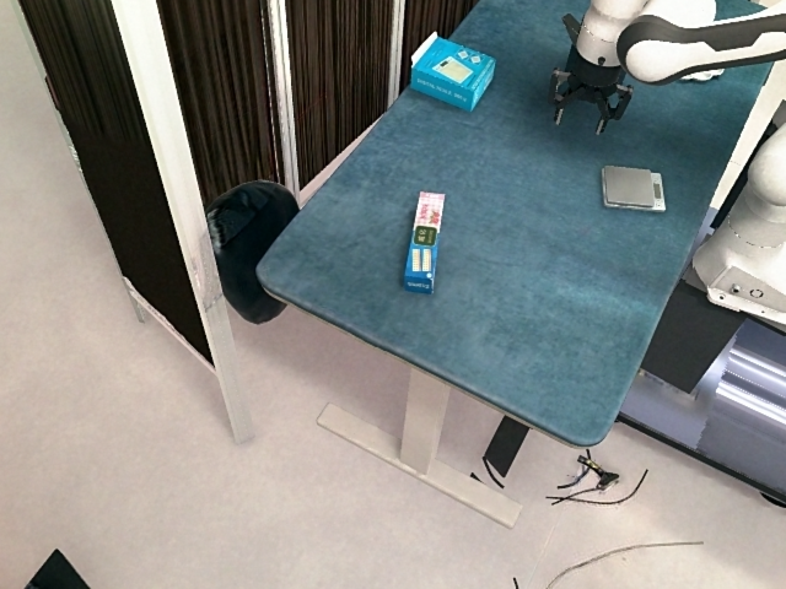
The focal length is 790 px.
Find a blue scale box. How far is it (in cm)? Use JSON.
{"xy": [453, 75], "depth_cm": 177.3}
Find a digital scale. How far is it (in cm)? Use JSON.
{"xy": [646, 194], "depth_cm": 164.3}
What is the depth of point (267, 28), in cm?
183.9
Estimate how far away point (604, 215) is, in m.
1.631
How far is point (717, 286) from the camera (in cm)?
151.1
